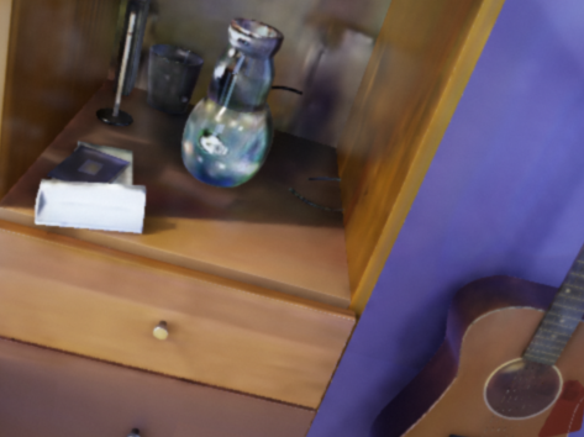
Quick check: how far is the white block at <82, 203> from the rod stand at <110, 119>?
~234 millimetres

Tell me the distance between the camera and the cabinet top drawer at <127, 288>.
Roughly 598 millimetres from the viewpoint.

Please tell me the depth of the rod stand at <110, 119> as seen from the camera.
Maybe 790 millimetres.

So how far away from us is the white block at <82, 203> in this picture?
Roughly 584 millimetres from the viewpoint.

